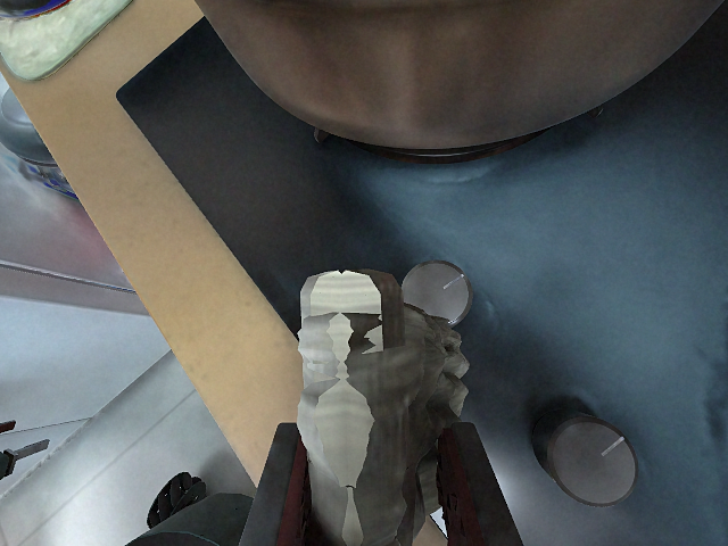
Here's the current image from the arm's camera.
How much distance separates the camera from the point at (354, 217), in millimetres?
Looks like 249 millimetres.
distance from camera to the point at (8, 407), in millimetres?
About 801 millimetres.
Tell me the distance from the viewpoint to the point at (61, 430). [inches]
Looks like 40.5 inches.
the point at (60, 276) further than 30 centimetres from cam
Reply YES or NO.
YES.
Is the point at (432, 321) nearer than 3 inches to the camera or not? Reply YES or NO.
NO.
